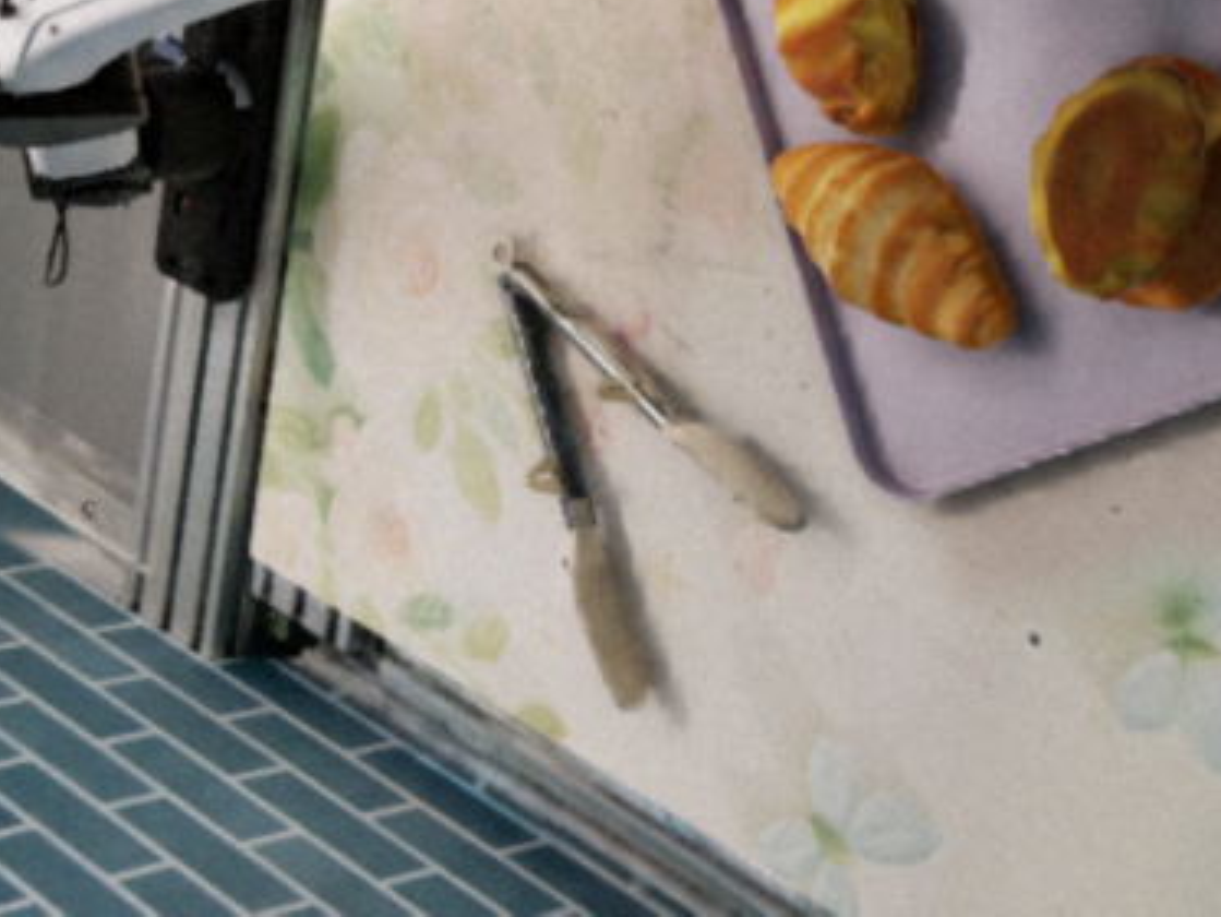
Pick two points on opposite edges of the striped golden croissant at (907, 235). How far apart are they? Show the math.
Actual size ~ 6.9 cm
Edge pixels: (831, 286), (961, 200)
Size in the image = sqrt((961 - 831)**2 + (286 - 200)**2) = 156 px
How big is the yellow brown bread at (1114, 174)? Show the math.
Actual size ~ 9.6 cm
Edge pixels: (1099, 300), (1128, 65)
Size in the image = sqrt((1128 - 1099)**2 + (300 - 65)**2) = 237 px
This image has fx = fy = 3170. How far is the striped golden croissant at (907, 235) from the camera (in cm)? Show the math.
Distance from the camera = focal length * actual size / size in the image = 3170 * 6.9 / 156 = 140.2 cm
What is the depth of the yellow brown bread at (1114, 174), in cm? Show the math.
Distance from the camera = focal length * actual size / size in the image = 3170 * 9.6 / 237 = 128.4 cm
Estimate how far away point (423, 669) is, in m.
1.71
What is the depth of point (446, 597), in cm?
167.2
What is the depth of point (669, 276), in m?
1.54
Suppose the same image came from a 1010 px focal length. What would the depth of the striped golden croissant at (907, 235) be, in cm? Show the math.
Distance from the camera = focal length * actual size / size in the image = 1010 * 6.9 / 156 = 44.7 cm
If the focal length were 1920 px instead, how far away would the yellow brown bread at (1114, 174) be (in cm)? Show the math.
Distance from the camera = focal length * actual size / size in the image = 1920 * 9.6 / 237 = 77.8 cm
